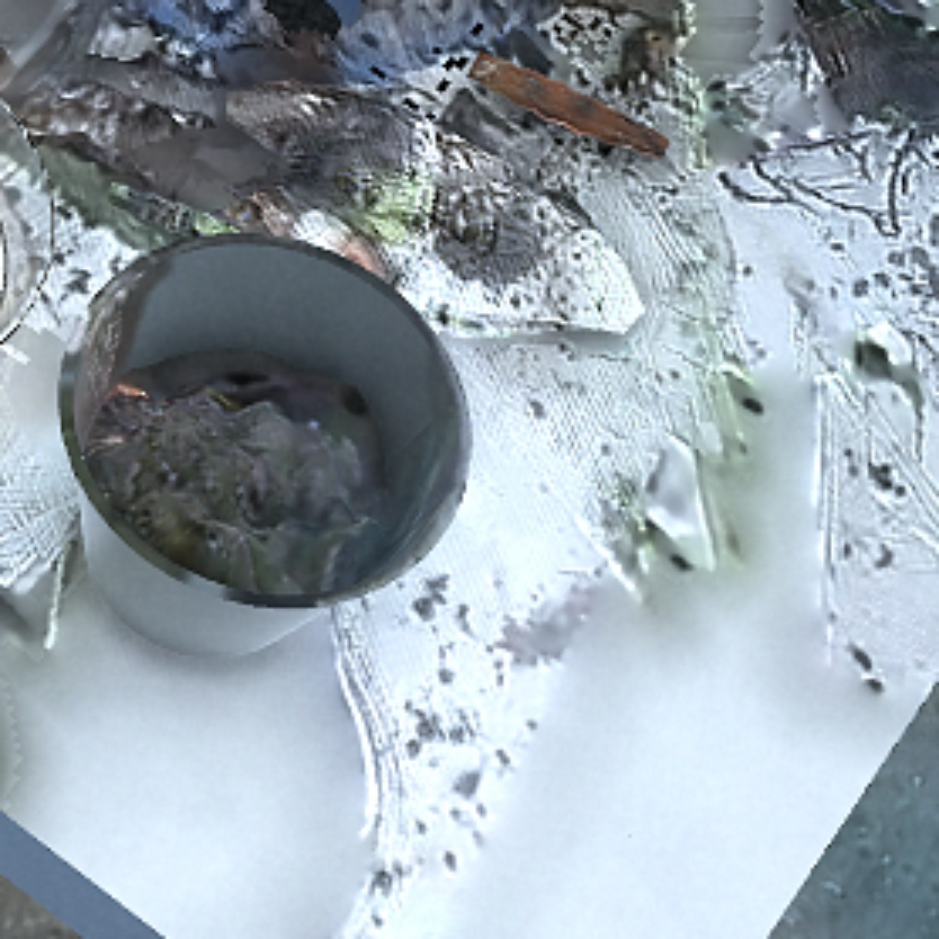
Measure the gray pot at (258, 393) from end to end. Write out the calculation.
Actual span ≈ 12.9 cm
Edge pixels: (163, 246), (337, 604)
Span in the image = √((337 − 163)² + (604 − 246)²) = 398 px
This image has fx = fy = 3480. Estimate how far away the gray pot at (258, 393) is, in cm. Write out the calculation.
Depth = focal length × actual span / span in the image = 3480 × 12.9 / 398 = 112.8 cm
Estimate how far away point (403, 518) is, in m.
1.100
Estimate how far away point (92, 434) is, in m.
1.110
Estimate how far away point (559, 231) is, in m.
1.222
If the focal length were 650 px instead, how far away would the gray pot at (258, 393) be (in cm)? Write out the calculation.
Depth = focal length × actual span / span in the image = 650 × 12.9 / 398 = 21.1 cm
